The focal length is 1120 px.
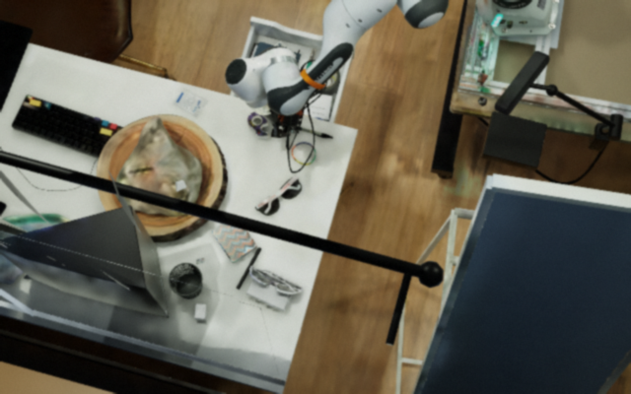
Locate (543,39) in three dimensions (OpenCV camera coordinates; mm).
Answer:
(636, -438, 3115)

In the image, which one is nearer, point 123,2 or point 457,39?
point 123,2

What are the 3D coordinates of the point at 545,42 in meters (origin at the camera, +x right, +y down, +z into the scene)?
(0.641, -0.430, 3.112)

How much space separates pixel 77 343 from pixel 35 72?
3.267 ft

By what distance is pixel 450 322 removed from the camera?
269.1cm

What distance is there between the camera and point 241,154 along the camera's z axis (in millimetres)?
3066

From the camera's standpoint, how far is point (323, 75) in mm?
2712

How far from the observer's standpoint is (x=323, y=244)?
1.556m

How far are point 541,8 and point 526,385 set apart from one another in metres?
1.020

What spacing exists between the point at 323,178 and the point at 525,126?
0.574 meters

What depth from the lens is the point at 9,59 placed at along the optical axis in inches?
123.26

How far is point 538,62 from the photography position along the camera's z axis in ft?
8.385

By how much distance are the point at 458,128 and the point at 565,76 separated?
2.106 feet

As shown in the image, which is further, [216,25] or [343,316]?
[216,25]

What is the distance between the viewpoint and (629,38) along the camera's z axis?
3163 mm

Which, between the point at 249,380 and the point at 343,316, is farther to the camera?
the point at 343,316

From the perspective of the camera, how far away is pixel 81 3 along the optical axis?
11.439 ft
